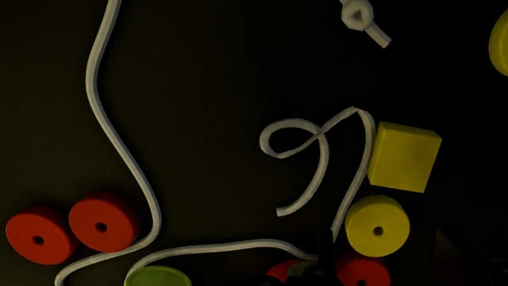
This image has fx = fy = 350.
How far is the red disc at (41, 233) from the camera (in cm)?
19.7
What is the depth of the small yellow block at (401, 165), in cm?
17.2
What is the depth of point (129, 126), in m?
0.177
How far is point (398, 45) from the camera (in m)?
0.157
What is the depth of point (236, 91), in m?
0.168
